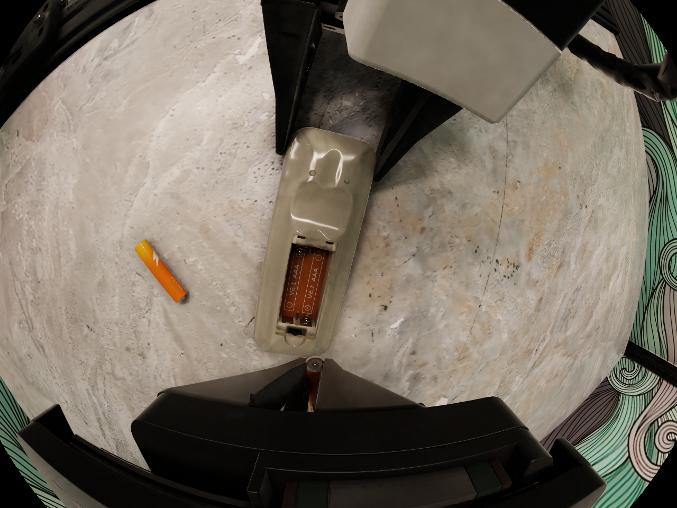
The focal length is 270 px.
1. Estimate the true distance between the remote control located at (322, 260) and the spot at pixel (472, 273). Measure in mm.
Approx. 114 mm.
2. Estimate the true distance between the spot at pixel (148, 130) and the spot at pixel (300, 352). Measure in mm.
Approx. 166 mm.
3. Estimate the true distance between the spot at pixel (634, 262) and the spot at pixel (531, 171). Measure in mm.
Approx. 386 mm.
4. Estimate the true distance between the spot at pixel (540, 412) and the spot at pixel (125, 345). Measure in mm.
Approx. 514 mm.
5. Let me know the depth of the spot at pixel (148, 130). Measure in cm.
Approx. 12.2 cm.
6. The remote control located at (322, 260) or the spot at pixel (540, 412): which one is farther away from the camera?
The spot at pixel (540, 412).
